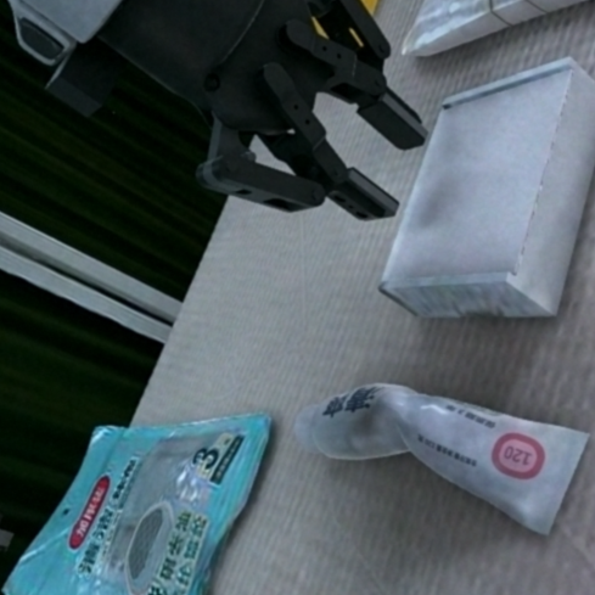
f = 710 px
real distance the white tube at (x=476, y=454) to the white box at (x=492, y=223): 11.5 cm
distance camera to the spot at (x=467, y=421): 33.3 cm
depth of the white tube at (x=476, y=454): 32.6 cm
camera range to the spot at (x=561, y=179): 35.7 cm
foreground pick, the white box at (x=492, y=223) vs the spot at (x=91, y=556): the white box at (x=492, y=223)
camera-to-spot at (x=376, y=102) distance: 37.6 cm
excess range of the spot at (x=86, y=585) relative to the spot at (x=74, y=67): 22.1 cm
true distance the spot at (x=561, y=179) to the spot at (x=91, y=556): 45.7 cm
